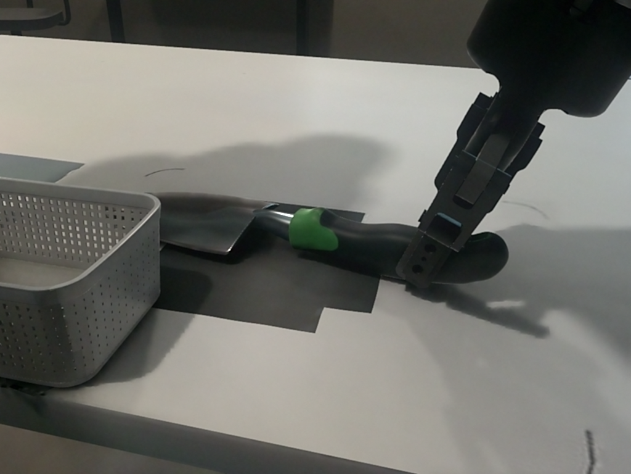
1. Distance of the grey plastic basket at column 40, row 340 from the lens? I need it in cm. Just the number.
25.3
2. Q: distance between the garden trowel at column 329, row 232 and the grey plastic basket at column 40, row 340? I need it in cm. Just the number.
17.4
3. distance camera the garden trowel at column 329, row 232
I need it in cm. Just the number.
35.8
